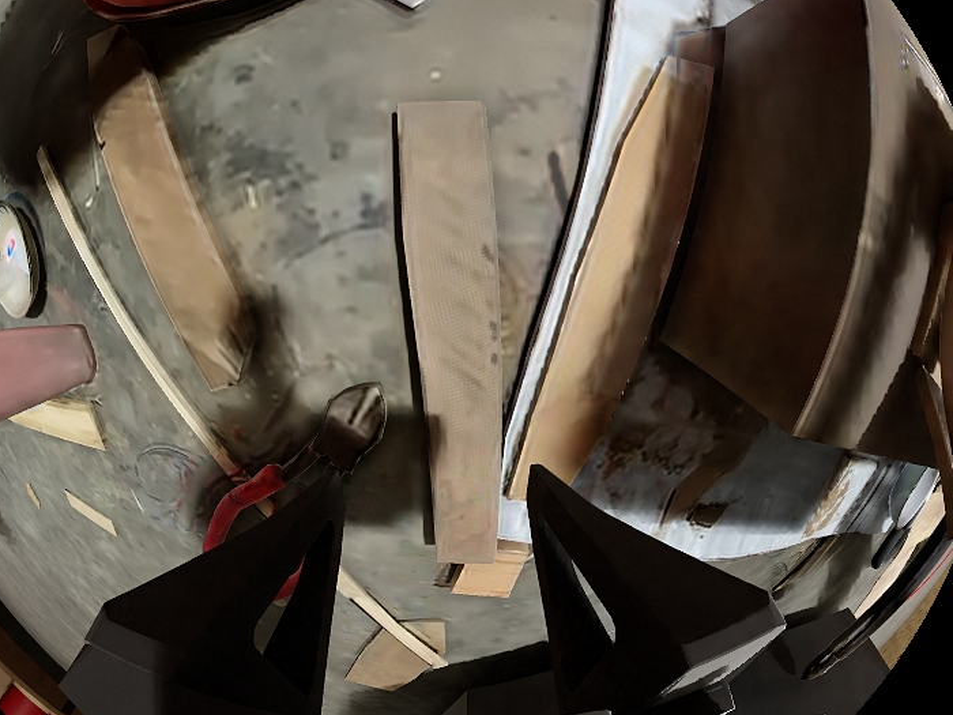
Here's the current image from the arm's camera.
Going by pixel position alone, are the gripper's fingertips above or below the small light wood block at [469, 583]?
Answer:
above
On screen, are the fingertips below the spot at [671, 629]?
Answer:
no
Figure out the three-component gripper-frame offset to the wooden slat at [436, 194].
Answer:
right 1 millimetre; up 75 millimetres; forward 80 millimetres
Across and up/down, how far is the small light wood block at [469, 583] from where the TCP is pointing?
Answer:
right 23 millimetres; down 144 millimetres
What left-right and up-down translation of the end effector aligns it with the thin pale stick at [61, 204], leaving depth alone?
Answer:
left 244 millimetres; up 96 millimetres
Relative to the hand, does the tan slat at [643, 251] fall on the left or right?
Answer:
right
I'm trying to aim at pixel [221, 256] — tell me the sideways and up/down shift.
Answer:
left 103 millimetres; up 51 millimetres
